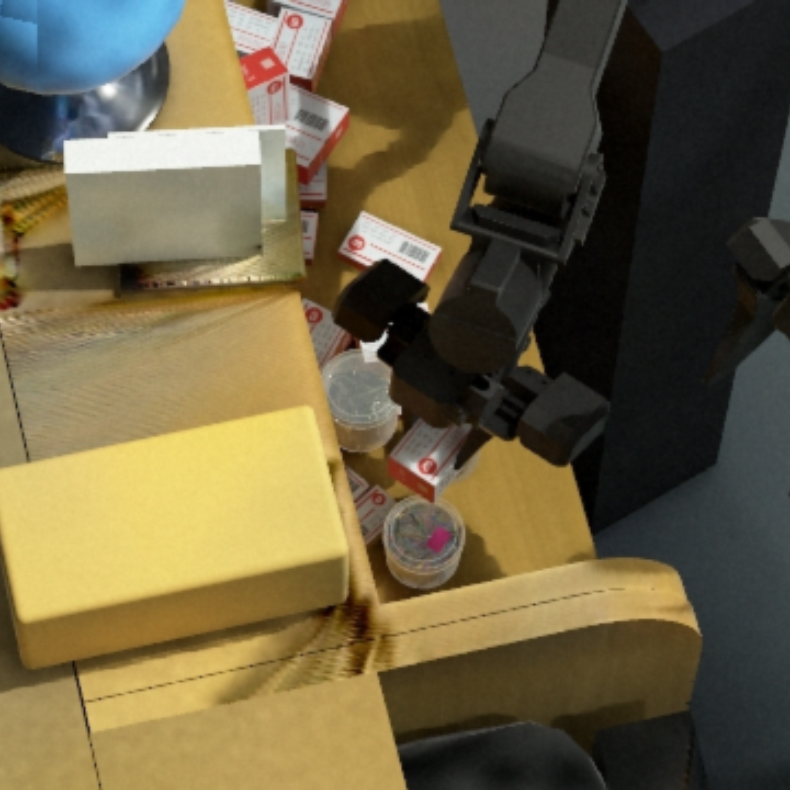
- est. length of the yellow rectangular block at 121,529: 0.2 m.
